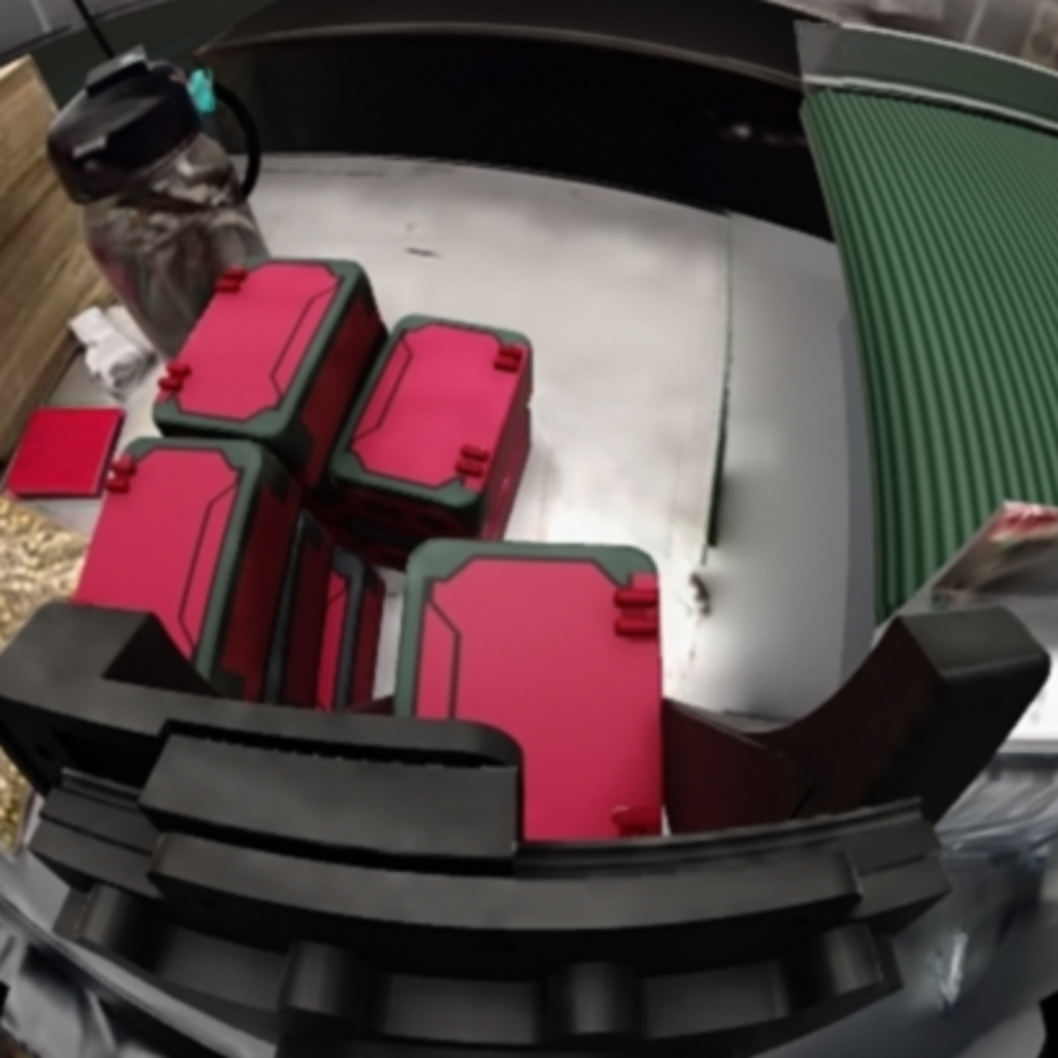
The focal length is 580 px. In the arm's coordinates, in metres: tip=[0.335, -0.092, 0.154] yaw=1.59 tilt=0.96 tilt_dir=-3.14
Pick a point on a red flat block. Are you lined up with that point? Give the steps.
Red flat block: at (63, 472)
Spot straight below the gripper: (520, 727)
Offset right in the picture ≈ -0.341 m
Offset up in the picture ≈ 0.148 m
Picture right, in the arm's axes = (cos(yaw), sin(yaw)) = (cos(1.59), sin(1.59)) = (-0.019, 1.000)
Picture up, in the arm's axes = (-sin(yaw), cos(yaw)) = (-1.000, -0.019)
Move = offset right × picture right + offset up × picture up = -0.341 × (-0.019, 1.000) + 0.148 × (-1.000, -0.019) = (-0.142, -0.344) m
Target = tip + move = (0.335, -0.092) + (-0.142, -0.344) = (0.193, -0.436) m
Length of the move = √((-0.142)² + (-0.344)²) = 0.372 m
Lined up (within 0.02 m)? 0.372 ≥ 0.02, so no
